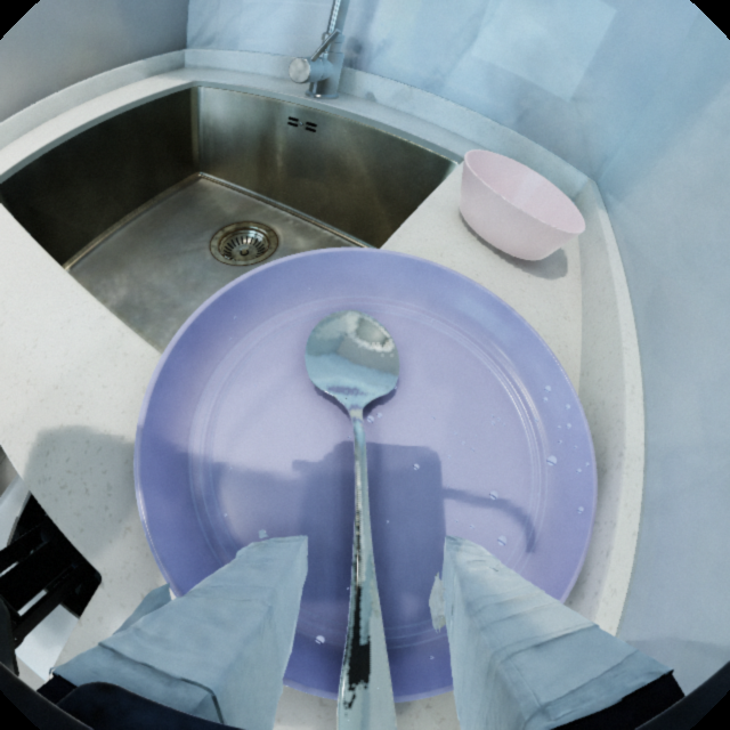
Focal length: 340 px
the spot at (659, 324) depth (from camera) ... 0.153 m
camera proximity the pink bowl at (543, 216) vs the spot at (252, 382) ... the spot at (252, 382)
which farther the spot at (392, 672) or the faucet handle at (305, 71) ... the faucet handle at (305, 71)
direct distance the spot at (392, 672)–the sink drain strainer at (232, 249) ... 0.559 m
